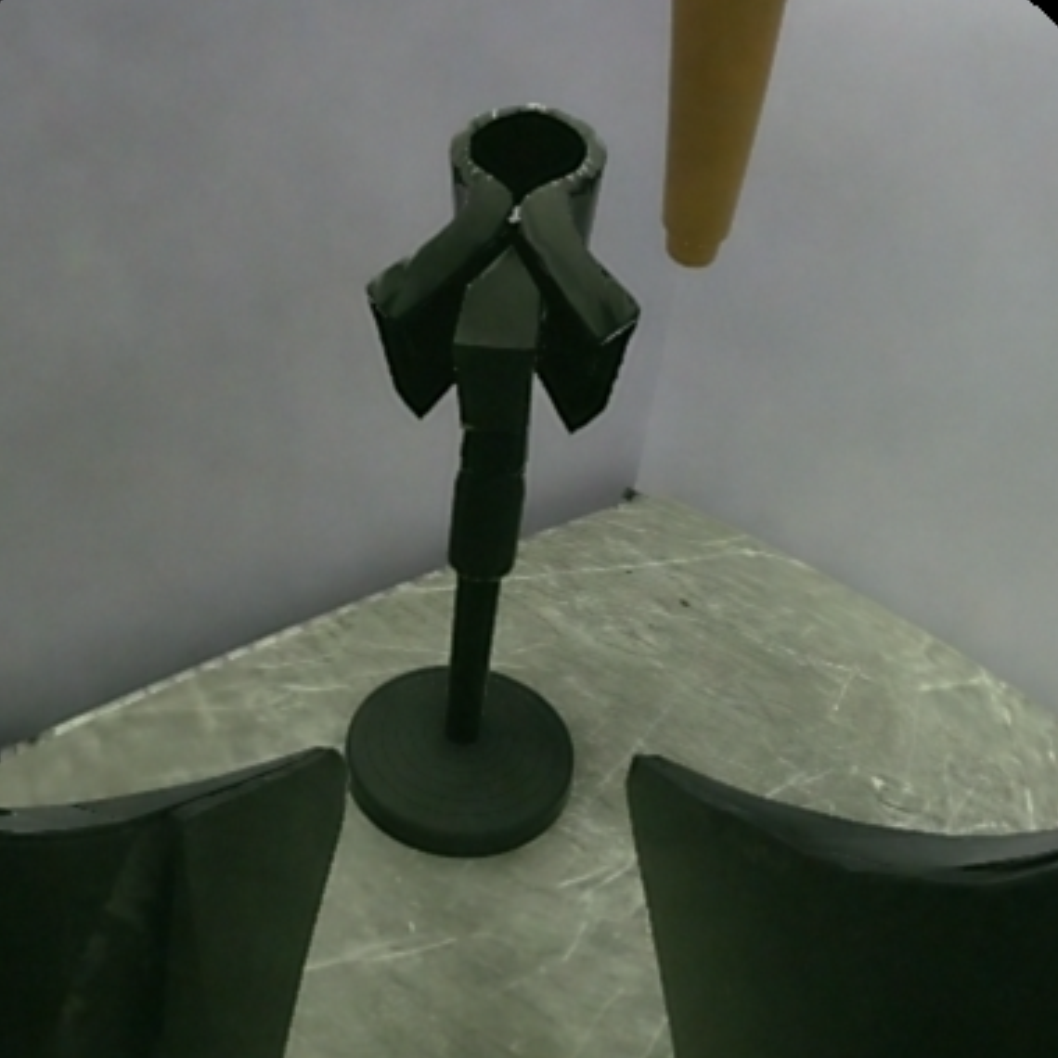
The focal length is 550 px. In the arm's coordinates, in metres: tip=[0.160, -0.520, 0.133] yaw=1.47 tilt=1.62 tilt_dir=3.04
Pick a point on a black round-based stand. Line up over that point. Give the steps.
Black round-based stand: pixel (549, 296)
Where the gripper would land: (448, 958)
Error right in the image ≈ 0.005 m
Error up in the image ≈ 0.079 m
Image right, in the arm's axes = (cos(yaw), sin(yaw)) = (cos(1.47), sin(1.47)) = (0.101, 0.995)
Image up, in the arm's axes = (-sin(yaw), cos(yaw)) = (-0.995, 0.101)
Move = error right * image right + error up * image up = 0.005 * (0.101, 0.995) + 0.079 * (-0.995, 0.101) = (-0.078, 0.013) m
New position = tip + move = (0.160, -0.520) + (-0.078, 0.013) = (0.082, -0.507) m
Distance to move = sqrt((-0.078)^2 + 0.013^2) = 0.079 m
Already lined up (within 0.02 m)? 0.079 >= 0.02, so no
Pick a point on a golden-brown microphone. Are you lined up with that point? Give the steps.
Golden-brown microphone: pixel (728, 112)
Where the gripper would land: (448, 958)
Error right in the image ≈ 0.052 m
Error up in the image ≈ 0.110 m
Image right, in the arm's axes = (cos(yaw), sin(yaw)) = (cos(1.47), sin(1.47)) = (0.101, 0.995)
Image up, in the arm's axes = (-sin(yaw), cos(yaw)) = (-0.995, 0.101)
Move = error right * image right + error up * image up = 0.052 * (0.101, 0.995) + 0.110 * (-0.995, 0.101) = (-0.104, 0.063) m
New position = tip + move = (0.160, -0.520) + (-0.104, 0.063) = (0.056, -0.457) m
Distance to move = sqrt((-0.104)^2 + 0.063^2) = 0.122 m
Lined up (within 0.02 m)? 0.122 >= 0.02, so no
